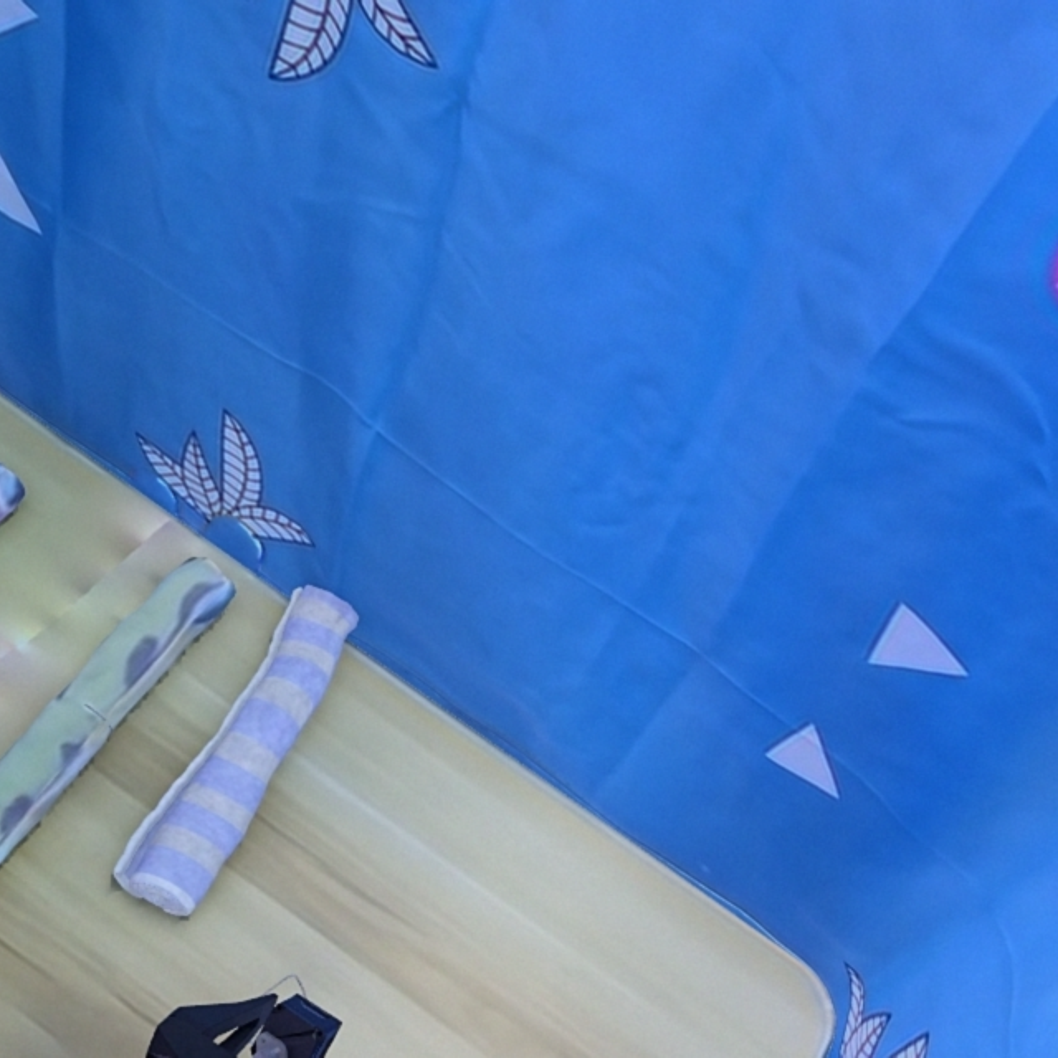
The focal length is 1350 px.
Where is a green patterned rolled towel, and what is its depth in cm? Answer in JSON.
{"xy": [142, 650], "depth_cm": 92.3}
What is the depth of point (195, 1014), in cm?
65.1
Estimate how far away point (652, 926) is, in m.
0.961
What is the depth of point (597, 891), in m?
0.963
